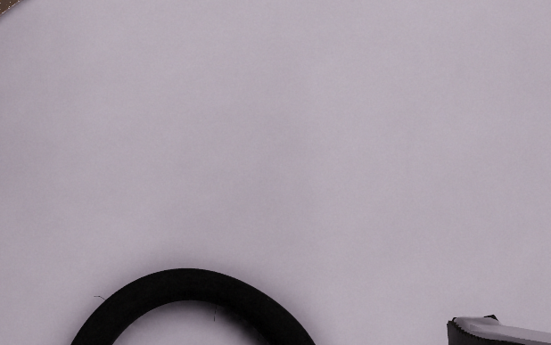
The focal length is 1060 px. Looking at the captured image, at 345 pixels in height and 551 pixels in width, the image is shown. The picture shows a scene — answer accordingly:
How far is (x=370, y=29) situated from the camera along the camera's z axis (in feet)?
0.62

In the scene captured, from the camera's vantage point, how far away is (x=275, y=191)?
7.00 inches

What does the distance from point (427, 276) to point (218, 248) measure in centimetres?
3.4

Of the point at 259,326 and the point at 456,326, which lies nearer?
the point at 456,326

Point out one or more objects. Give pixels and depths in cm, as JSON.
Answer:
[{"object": "black ring", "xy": [265, 315], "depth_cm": 16.2}]

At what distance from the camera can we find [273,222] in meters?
0.18

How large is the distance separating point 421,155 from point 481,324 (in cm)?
7.6

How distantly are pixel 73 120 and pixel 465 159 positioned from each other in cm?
6.7

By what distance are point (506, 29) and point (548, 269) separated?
43 mm

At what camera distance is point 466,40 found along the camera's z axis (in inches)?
7.40

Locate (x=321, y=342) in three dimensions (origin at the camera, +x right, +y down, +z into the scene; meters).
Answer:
(0.007, 0.027, 0.170)

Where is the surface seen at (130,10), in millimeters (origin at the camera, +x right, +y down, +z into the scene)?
(-26, -29, 187)

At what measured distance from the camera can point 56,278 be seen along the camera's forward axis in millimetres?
172

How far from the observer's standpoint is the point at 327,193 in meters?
0.18

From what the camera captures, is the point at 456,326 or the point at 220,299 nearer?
the point at 456,326

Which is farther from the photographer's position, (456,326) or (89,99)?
(89,99)

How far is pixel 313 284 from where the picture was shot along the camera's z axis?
17.3 centimetres

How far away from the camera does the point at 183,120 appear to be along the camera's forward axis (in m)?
0.18
